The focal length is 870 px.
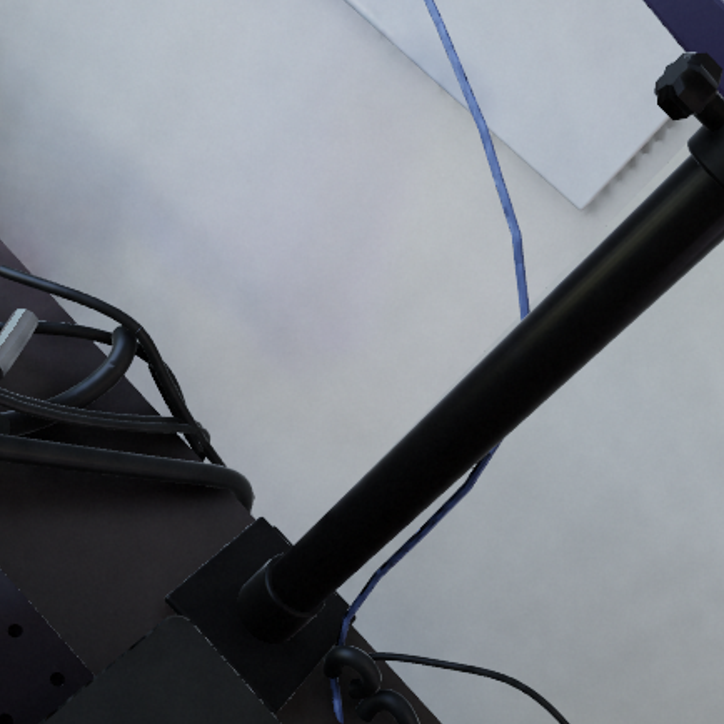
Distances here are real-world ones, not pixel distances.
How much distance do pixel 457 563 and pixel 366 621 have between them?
164 mm

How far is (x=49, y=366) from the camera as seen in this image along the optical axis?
1.509 ft

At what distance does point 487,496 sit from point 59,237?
0.57 meters

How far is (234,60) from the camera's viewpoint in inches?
33.38

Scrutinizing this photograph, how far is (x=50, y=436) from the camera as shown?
1.414 ft

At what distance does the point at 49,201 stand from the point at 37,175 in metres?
0.03

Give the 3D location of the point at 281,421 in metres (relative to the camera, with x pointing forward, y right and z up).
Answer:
(0.997, -0.092, -0.068)

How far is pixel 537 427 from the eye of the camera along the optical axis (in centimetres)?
87.1

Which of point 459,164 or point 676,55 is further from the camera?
point 459,164

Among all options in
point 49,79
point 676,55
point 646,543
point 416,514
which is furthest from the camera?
point 49,79

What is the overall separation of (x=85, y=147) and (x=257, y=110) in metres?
0.22

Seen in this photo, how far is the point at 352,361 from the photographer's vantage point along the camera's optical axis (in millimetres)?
927

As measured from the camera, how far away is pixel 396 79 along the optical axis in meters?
0.79

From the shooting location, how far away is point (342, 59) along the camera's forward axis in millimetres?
804

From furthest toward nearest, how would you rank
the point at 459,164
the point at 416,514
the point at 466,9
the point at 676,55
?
the point at 459,164 → the point at 466,9 → the point at 676,55 → the point at 416,514

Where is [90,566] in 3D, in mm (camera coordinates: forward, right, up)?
(396, -123, -93)

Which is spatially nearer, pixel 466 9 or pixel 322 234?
pixel 466 9

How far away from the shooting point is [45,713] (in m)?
0.33

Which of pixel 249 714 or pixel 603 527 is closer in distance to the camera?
pixel 249 714

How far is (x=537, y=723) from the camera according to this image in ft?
3.35

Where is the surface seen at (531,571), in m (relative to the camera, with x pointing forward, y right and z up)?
(0.940, 0.184, -0.227)

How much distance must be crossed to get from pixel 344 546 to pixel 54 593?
127 millimetres

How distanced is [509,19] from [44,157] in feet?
1.80
